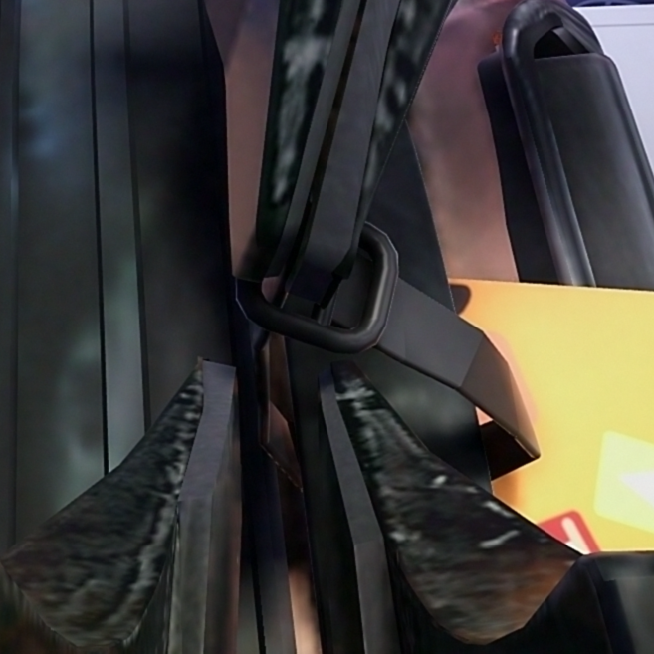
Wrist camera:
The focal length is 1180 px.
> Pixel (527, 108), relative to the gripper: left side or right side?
Right
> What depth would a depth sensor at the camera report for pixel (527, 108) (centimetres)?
21.9 centimeters
